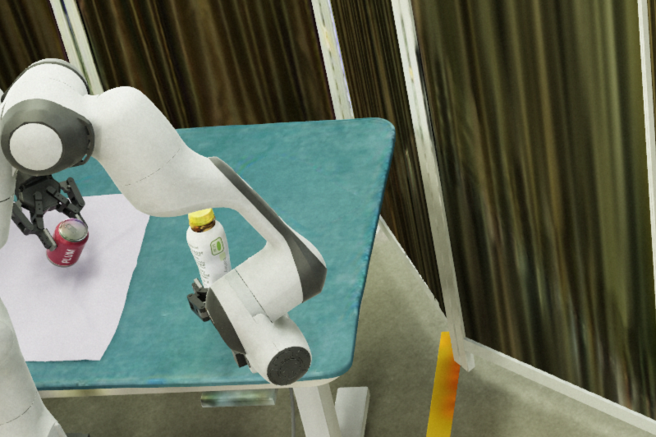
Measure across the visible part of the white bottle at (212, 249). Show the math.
Physical span ≈ 6.0 cm
Opposite edges: (193, 257), (228, 244)
Span in the image = √((228 - 193)² + (257 - 244)²) = 37 px
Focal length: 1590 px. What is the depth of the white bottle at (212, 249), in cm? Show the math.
Depth = focal length · physical span / span in the image = 1590 · 6.0 / 37 = 257.8 cm
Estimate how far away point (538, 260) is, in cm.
313.8
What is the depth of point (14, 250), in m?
2.938
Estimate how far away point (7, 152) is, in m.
2.065
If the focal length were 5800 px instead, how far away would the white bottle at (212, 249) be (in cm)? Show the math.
Depth = focal length · physical span / span in the image = 5800 · 6.0 / 37 = 940.5 cm
